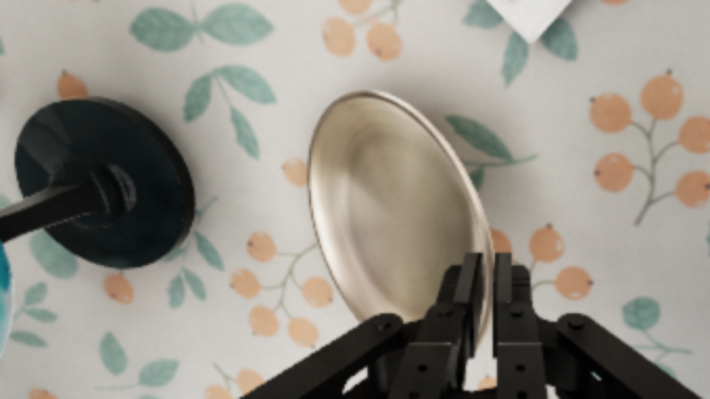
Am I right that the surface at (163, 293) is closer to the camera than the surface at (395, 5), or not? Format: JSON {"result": false}
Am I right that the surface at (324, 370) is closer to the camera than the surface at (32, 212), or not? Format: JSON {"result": true}
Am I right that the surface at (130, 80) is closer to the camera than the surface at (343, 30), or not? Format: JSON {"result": false}
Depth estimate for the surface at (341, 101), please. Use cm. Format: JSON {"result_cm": 24.3}
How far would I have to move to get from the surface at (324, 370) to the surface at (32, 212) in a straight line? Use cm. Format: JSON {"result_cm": 21.7}
